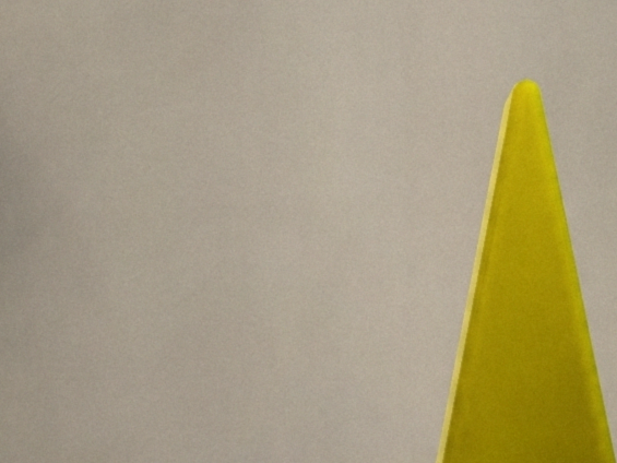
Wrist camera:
need distance the spot at pixel x=428, y=34 to the spot at pixel x=237, y=366
Answer in metres. Just the number. 0.070
need distance the spot at pixel x=536, y=133 to the spot at pixel x=1, y=91
Answer in metres. Just the number. 0.202
need distance the spot at pixel x=399, y=366 to the spot at pixel x=240, y=84
Answer in metres. Just the number. 0.059
Let me know the depth of the spot at pixel x=536, y=133. Answer in metres. Just the number. 0.075
